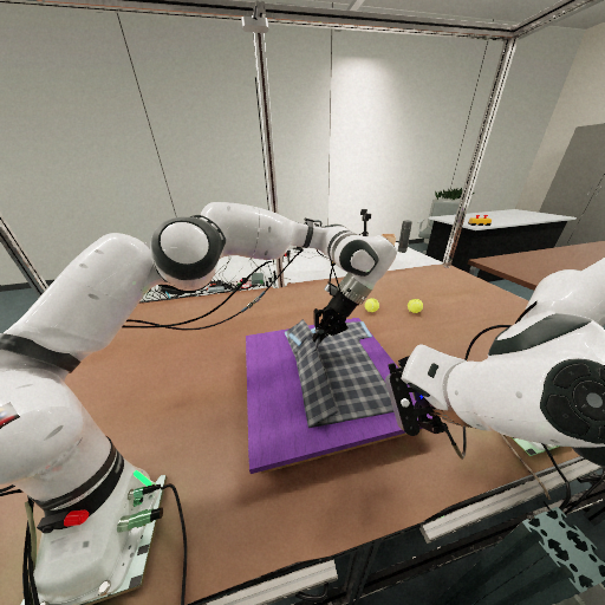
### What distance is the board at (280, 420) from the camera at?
60.1 centimetres

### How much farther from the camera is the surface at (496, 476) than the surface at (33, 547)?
16.2 centimetres

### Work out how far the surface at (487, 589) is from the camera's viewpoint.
49.2 centimetres

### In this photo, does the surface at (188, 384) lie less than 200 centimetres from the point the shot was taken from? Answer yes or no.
yes

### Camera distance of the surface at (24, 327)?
32.4 centimetres

